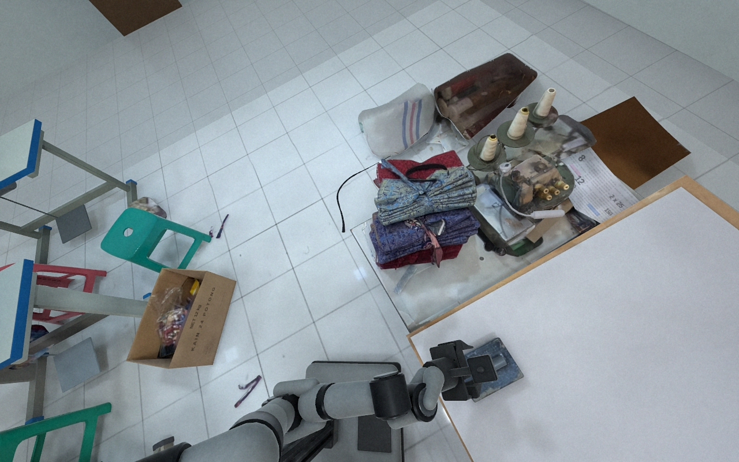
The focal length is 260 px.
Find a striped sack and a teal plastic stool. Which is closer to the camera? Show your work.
Striped sack: pixel (408, 118), depth ~ 179.9 cm
Teal plastic stool: pixel (136, 245), depth ~ 158.5 cm
Comparison: 158.5 < 179.9
Answer: teal plastic stool
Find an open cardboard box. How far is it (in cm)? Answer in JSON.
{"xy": [200, 327], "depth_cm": 152.0}
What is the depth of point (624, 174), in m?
1.21
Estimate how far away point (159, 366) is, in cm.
135.4
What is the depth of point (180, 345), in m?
1.39
